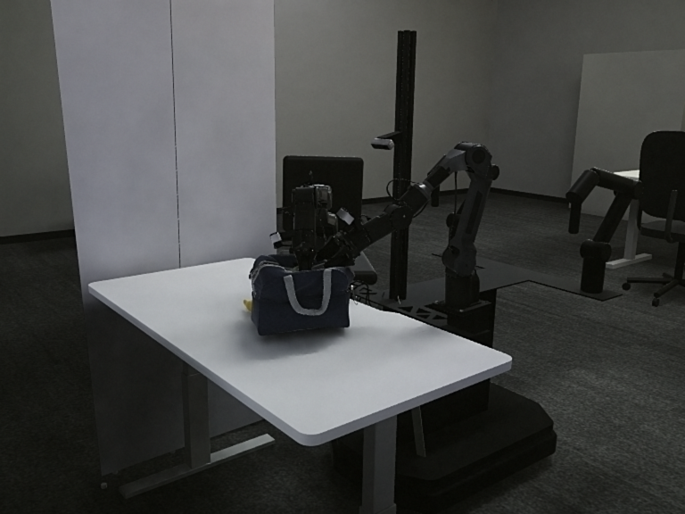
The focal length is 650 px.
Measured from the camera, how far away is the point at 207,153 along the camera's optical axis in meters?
2.23

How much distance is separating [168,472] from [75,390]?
896 millimetres

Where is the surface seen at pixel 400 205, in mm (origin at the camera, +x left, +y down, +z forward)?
(-149, -131, 1649)

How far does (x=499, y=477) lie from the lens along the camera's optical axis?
214.9cm

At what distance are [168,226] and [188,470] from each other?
0.84m

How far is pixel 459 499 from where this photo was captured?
2.04 m

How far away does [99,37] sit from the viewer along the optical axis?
1.93 m

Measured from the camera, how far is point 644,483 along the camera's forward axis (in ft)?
7.33

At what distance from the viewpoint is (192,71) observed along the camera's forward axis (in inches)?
84.11

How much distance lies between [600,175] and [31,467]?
216.8 cm

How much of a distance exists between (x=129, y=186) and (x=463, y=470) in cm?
139.7

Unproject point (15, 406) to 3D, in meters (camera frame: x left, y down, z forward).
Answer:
(1.375, 0.628, 2.718)

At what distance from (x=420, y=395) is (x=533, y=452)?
114.5 centimetres

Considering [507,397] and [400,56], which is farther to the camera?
[507,397]

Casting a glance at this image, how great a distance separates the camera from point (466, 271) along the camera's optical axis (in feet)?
5.61

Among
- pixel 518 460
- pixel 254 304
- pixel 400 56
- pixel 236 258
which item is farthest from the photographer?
pixel 236 258

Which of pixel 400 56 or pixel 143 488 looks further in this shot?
pixel 143 488

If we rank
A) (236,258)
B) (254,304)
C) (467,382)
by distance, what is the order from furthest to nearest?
(236,258), (254,304), (467,382)

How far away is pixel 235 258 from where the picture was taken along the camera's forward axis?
2385mm

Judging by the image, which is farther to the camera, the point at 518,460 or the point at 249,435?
the point at 249,435

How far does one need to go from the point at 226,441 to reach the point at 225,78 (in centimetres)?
134.1

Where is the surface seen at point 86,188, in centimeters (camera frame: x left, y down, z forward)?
(78.8, -21.0, 199.3)

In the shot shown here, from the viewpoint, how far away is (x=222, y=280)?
2.09 m
